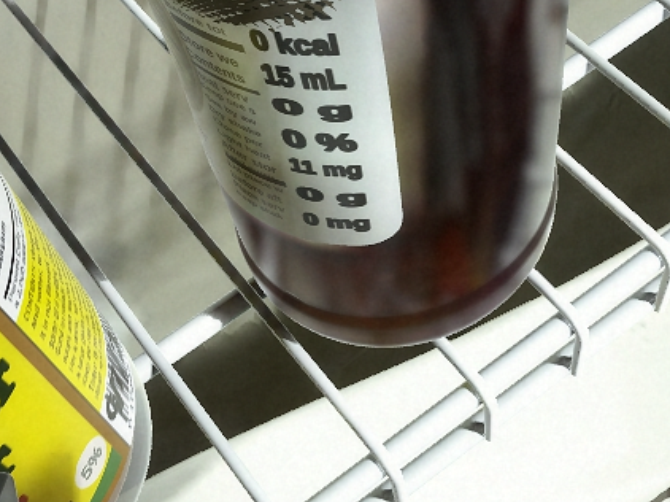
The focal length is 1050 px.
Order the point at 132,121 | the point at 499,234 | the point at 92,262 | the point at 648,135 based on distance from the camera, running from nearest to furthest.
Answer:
1. the point at 499,234
2. the point at 92,262
3. the point at 132,121
4. the point at 648,135

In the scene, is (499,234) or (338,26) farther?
(499,234)

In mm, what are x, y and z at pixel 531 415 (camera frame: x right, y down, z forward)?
(83, 69, 439)

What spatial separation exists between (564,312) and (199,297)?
516 mm

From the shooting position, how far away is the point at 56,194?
57.0 cm

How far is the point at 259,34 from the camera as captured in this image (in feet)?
0.457

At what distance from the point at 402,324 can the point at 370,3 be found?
0.289 ft

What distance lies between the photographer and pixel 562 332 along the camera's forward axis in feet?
0.732

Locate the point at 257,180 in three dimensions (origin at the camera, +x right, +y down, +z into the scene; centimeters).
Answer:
(-1.3, -1.2, 17.6)

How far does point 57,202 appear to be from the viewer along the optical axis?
0.575 metres

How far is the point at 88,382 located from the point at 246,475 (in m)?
0.048

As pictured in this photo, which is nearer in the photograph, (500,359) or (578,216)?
(500,359)

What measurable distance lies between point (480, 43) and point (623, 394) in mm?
335

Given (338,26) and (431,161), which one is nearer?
(338,26)

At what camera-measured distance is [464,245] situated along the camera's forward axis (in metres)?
0.190

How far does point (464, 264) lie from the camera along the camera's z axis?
0.640ft

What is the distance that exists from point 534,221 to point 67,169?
404 millimetres

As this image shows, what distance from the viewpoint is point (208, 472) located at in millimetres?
394

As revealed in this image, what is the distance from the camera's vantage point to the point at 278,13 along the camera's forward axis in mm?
134

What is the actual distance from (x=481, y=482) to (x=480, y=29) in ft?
0.972

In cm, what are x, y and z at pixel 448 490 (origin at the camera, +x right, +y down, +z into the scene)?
(4.4, 9.3, 40.4)

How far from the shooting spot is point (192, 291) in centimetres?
70.9

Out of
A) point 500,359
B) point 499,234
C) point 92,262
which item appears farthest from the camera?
point 92,262
